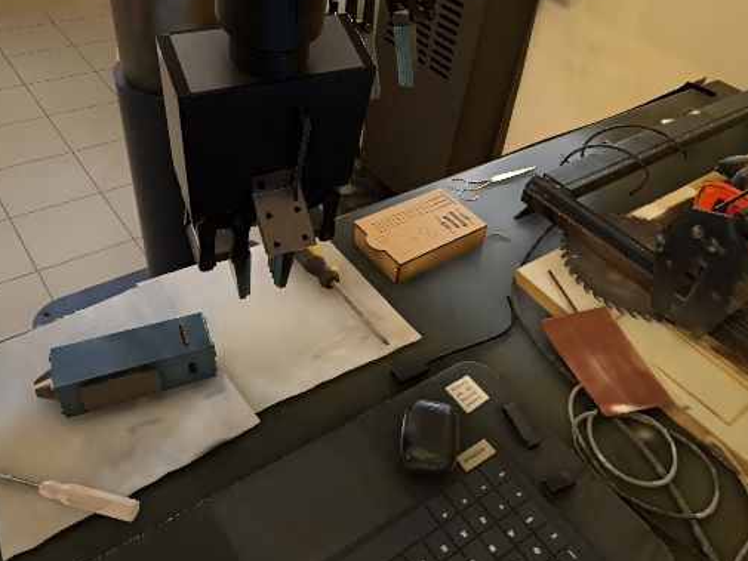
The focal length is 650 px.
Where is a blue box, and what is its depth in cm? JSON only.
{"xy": [157, 363], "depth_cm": 53.7}
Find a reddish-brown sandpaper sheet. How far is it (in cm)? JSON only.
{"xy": [612, 392], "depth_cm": 60.4}
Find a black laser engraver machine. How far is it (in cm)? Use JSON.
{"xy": [689, 281], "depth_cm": 63.4}
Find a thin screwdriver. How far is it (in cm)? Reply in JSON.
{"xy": [126, 505], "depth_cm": 47.2}
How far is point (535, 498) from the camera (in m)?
0.495
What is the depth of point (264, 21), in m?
0.257
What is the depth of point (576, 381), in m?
0.624
